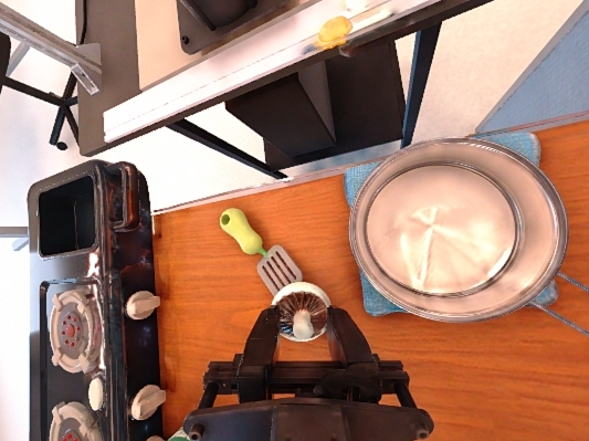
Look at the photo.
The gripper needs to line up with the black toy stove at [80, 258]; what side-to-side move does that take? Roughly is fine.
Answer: Left: 9 in
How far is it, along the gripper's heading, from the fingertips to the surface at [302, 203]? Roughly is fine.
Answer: Around 2 in
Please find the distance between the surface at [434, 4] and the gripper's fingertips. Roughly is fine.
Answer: Around 10 in
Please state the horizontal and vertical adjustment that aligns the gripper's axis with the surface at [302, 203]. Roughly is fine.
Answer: Left: 0 in, then up: 3 in
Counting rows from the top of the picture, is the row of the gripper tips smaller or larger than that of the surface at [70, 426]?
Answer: Smaller
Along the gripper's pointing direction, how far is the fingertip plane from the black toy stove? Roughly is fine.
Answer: Around 3 in
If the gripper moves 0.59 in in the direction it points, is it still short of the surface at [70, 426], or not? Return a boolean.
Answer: True
